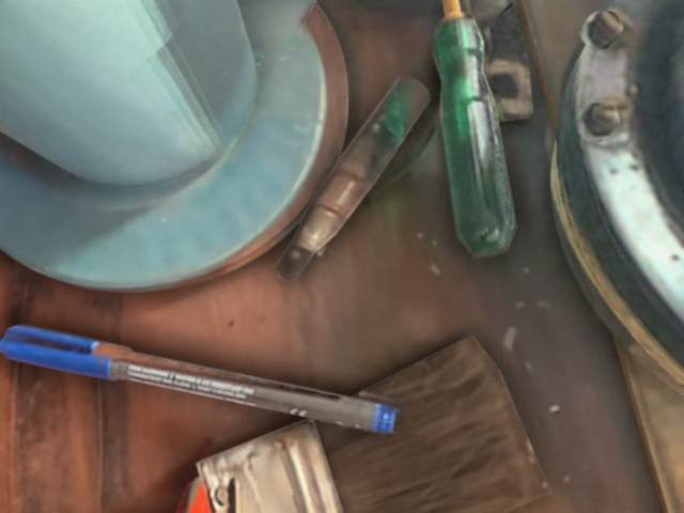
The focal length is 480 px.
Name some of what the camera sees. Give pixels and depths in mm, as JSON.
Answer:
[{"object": "pen", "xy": [49, 344], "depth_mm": 164}, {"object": "green screwdriver", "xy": [473, 162], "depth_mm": 169}]

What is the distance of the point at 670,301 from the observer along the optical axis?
122mm

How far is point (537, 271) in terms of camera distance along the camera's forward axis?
0.184 metres

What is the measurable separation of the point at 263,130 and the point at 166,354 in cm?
9.1

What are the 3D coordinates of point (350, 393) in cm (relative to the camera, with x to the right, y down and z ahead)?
(0.3, 5.0, 17.3)

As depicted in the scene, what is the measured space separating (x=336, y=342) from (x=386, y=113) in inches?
3.50

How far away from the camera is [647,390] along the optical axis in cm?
16.9

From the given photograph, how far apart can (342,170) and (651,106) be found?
98 mm

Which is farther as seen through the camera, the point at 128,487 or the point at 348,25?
the point at 348,25

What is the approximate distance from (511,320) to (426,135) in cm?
8.2

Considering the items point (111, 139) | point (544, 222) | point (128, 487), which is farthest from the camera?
point (544, 222)

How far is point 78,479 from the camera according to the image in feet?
0.542

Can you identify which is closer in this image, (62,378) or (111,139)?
(111,139)

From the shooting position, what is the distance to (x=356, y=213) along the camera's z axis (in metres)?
0.191

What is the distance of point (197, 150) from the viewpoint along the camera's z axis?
0.166m

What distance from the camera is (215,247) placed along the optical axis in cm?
17.4

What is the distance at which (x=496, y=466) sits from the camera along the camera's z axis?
6.00 inches

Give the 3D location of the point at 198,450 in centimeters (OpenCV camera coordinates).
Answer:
(-5.0, 6.8, 16.8)
